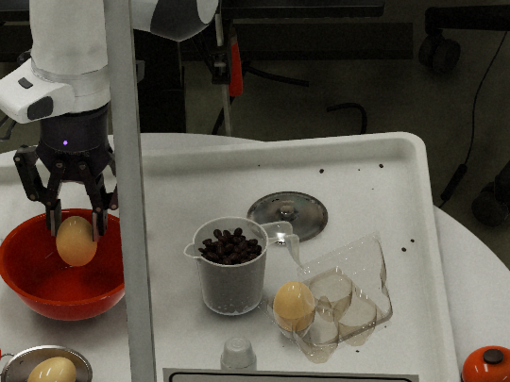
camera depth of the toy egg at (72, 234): 14.2 feet
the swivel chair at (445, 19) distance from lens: 18.7 feet
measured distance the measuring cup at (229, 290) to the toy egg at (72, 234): 0.6 feet
